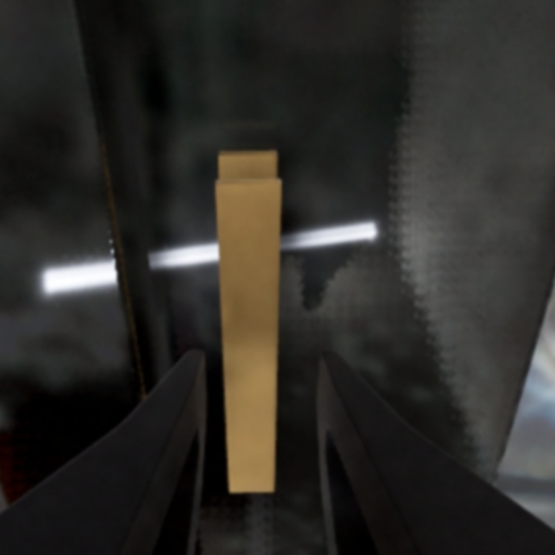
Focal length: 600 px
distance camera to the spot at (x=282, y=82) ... 10 centimeters
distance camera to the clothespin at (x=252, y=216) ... 10 centimeters
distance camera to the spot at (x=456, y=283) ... 13 centimeters
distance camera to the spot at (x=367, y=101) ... 10 centimeters
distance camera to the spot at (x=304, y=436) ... 15 centimeters
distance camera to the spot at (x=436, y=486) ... 7 centimeters
